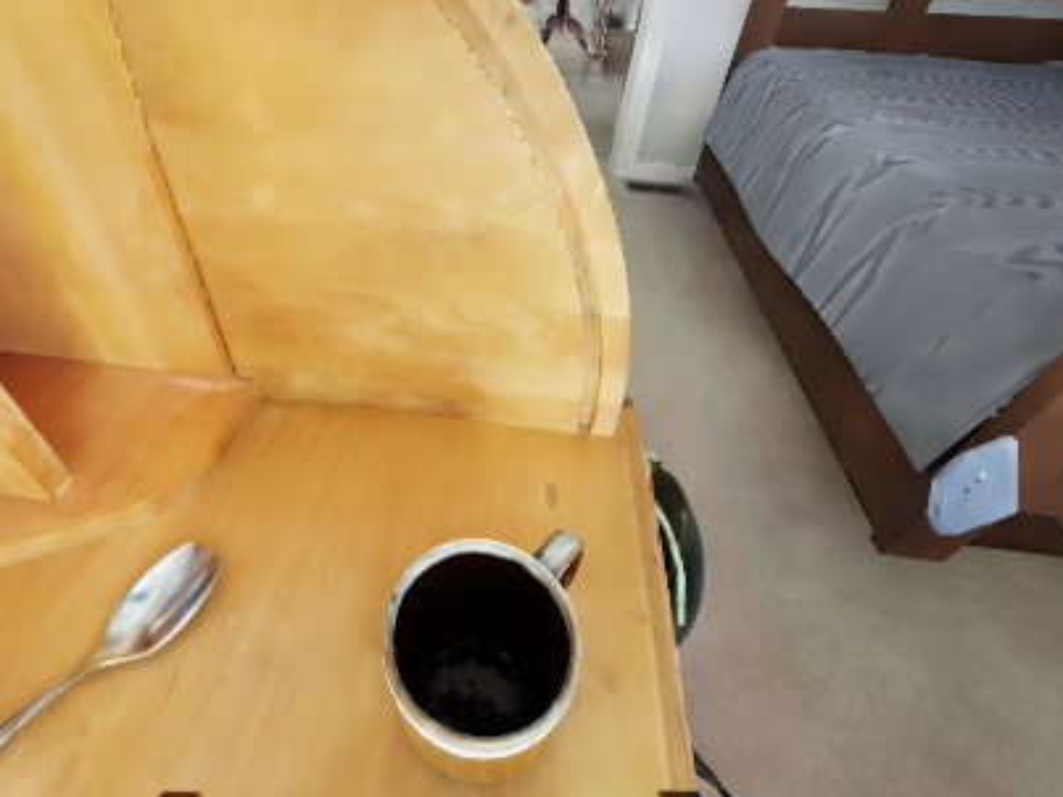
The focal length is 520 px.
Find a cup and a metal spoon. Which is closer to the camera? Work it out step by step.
Cup: pixel (497, 700), depth ≈ 24.4 cm
Metal spoon: pixel (191, 581), depth ≈ 28.2 cm
Depths: 24.4 < 28.2
Closer: cup
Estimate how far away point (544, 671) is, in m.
0.234
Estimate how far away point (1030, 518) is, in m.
1.118
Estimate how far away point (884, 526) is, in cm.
107.5
